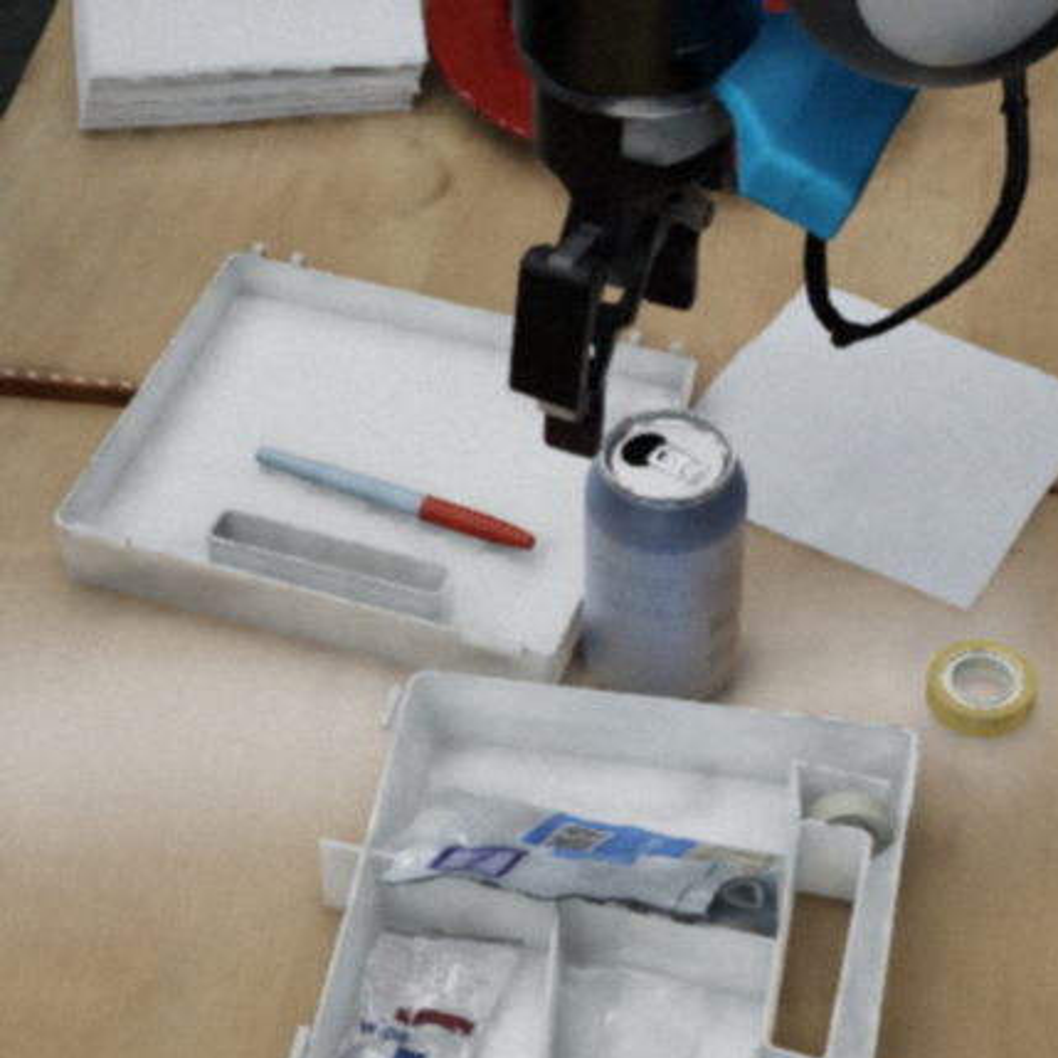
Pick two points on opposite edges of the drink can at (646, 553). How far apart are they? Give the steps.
True size ≈ 6.5 cm
Opposite edges: (584, 553), (744, 555)
Size in pixels = sqrt((744 - 584)^2 + (555 - 553)^2) = 160 px
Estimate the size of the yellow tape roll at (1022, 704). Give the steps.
True size ≈ 4.5 cm
Opposite edges: (927, 689), (1035, 689)
Size in pixels = 1035 - 927 = 108 px
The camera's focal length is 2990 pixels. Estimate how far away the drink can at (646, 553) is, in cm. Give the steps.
Distance = focal length * true size / size in pixels = 2990 * 6.5 / 160 = 121.5 cm
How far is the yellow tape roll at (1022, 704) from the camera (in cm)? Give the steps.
Distance = focal length * true size / size in pixels = 2990 * 4.5 / 108 = 124.6 cm
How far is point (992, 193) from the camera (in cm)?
150.8
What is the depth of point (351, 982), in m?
1.133
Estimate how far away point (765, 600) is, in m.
1.303
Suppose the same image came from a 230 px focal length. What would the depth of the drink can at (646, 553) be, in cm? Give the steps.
Distance = focal length * true size / size in pixels = 230 * 6.5 / 160 = 9.3 cm
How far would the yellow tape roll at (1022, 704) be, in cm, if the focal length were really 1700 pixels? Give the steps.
Distance = focal length * true size / size in pixels = 1700 * 4.5 / 108 = 70.8 cm
